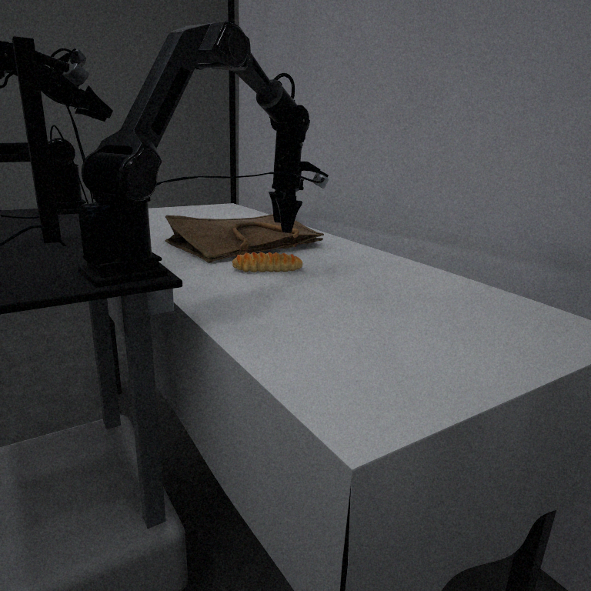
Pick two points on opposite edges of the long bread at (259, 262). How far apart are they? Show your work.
Real span: about 16.2 cm
Edge pixels: (232, 262), (302, 262)
Span in pixels = 302 - 232 = 70 px
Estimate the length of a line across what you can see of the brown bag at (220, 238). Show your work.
Real span: about 42.3 cm
Edge pixels: (165, 239), (316, 237)
Span in pixels = sqrt((316 - 165)^2 + (239 - 237)^2) = 151 px
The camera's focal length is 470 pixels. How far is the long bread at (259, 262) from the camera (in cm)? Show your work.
Distance from the camera = focal length * real span / span in pixels = 470 * 16.2 / 70 = 108.8 cm
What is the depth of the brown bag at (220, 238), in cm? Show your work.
Distance from the camera = focal length * real span / span in pixels = 470 * 42.3 / 151 = 131.7 cm
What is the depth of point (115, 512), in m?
1.033
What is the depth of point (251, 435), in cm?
66.3
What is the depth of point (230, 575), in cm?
117.5
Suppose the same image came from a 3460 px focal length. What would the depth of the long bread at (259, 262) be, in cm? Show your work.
Distance from the camera = focal length * real span / span in pixels = 3460 * 16.2 / 70 = 800.7 cm
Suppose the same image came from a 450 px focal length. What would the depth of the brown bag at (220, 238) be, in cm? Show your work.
Distance from the camera = focal length * real span / span in pixels = 450 * 42.3 / 151 = 126.1 cm
